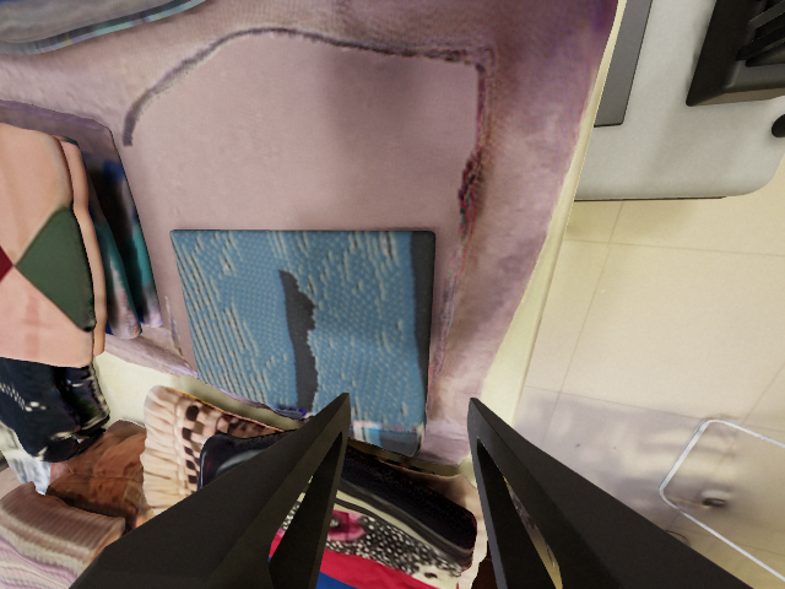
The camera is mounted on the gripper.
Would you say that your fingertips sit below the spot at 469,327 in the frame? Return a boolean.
true
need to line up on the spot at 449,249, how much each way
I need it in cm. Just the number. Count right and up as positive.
[2, 5]
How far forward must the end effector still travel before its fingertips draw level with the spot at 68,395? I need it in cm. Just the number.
13
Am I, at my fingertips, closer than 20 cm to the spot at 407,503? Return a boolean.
true
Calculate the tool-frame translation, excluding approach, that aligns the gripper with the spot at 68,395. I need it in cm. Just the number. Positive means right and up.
[-38, -13]
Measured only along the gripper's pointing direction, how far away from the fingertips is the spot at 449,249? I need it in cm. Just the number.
7
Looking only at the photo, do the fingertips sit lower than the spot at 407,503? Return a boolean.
false
